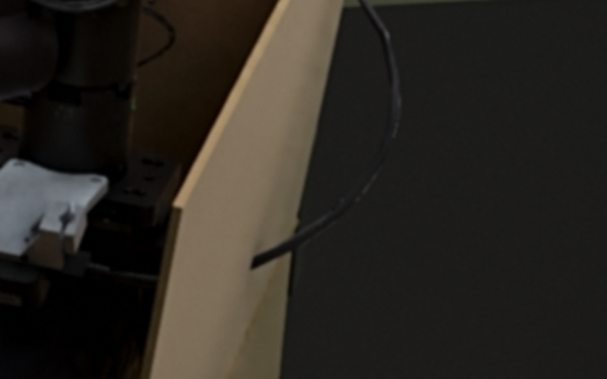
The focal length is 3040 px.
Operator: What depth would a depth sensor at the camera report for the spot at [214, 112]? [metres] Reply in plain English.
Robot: About 1.64 metres from the camera.
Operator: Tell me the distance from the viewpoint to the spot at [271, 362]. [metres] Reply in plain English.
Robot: The depth is 1.67 metres.
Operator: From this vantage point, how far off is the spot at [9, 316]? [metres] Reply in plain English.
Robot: The depth is 1.55 metres.
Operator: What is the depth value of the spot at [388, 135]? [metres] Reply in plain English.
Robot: Looks like 1.49 metres.
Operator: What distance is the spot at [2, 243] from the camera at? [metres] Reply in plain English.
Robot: Maybe 1.48 metres.
